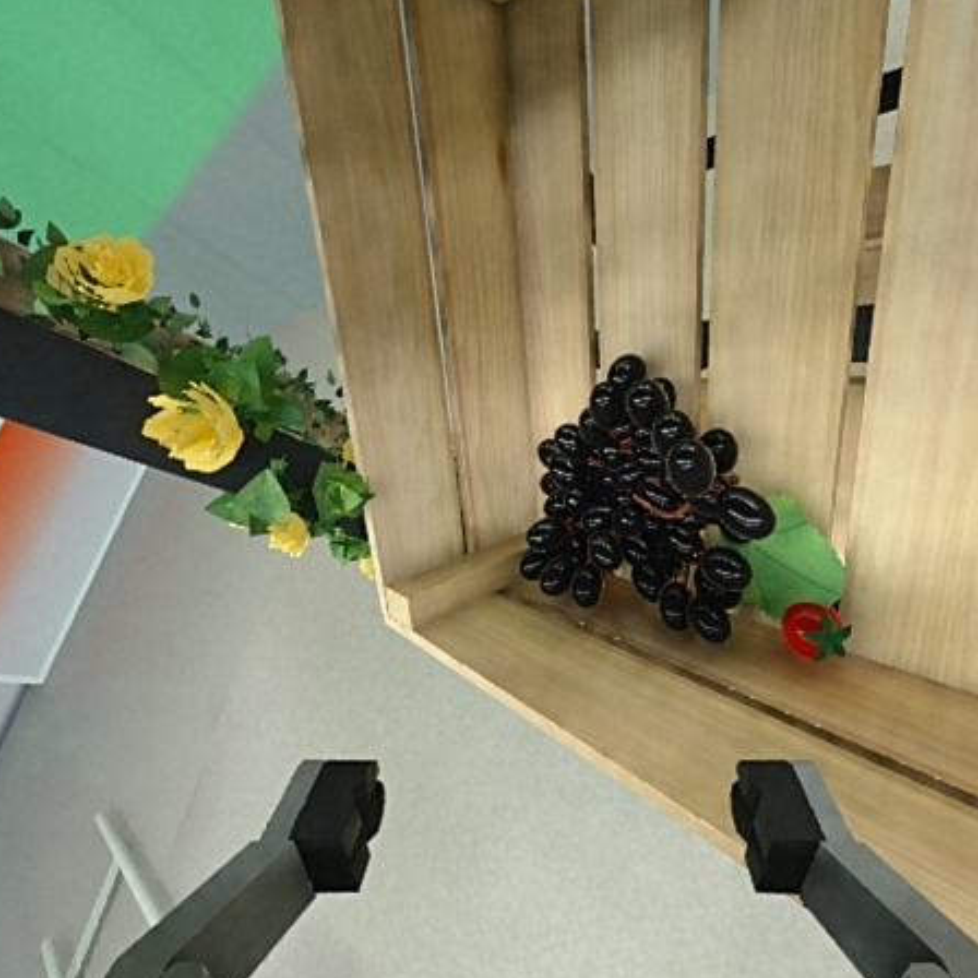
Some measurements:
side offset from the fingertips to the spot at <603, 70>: 2 centimeters right
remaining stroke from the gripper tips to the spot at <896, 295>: 14 centimeters
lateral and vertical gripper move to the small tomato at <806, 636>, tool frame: 11 centimeters right and 6 centimeters down
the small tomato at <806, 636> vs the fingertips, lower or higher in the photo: Higher
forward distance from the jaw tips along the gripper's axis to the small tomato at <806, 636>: 11 centimeters
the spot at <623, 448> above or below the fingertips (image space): Above
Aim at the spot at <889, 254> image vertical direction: Up
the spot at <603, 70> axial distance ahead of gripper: 26 centimeters
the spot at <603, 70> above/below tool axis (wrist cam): 19 centimeters up
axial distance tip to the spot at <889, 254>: 15 centimeters
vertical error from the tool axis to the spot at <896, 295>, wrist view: 9 centimeters up
